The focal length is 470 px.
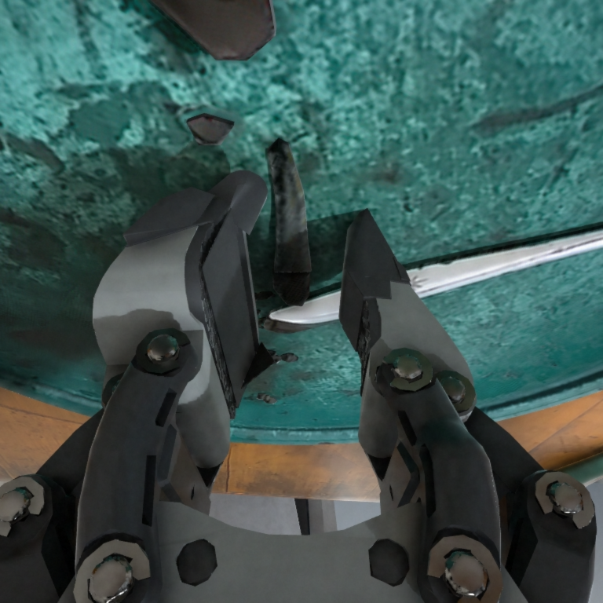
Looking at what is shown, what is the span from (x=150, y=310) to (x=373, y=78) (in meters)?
0.064

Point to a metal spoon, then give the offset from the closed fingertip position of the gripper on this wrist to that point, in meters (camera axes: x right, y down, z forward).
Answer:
[546, 248], offset (0.066, 0.004, -0.001)

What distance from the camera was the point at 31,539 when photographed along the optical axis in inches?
2.84

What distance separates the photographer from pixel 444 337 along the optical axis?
98mm

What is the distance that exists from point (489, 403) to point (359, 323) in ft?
0.382

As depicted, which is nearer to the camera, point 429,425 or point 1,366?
point 429,425

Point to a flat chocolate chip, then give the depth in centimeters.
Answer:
(216, 129), 10.2 centimeters

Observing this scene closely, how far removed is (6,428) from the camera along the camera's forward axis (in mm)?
245

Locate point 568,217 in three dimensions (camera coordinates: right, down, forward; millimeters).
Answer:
(70, -22, 123)

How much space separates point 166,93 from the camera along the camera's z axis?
0.324 ft

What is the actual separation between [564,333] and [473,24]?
0.369 ft

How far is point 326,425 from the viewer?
0.709ft

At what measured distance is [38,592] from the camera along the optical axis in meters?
0.066

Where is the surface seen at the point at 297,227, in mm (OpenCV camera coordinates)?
(-1, -19, 122)

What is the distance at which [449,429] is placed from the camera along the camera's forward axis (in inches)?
2.78

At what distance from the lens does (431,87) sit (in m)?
0.097

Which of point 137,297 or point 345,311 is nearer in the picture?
point 137,297

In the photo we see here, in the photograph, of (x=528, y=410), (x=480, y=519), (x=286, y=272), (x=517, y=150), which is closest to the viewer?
(x=480, y=519)

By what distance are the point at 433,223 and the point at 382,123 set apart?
33mm
